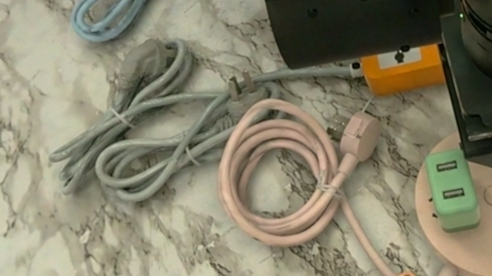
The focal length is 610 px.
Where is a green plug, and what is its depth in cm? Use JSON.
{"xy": [447, 183], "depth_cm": 38.1}
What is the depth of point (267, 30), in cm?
58.5
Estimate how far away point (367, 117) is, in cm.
47.1
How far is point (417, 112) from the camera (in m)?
0.497
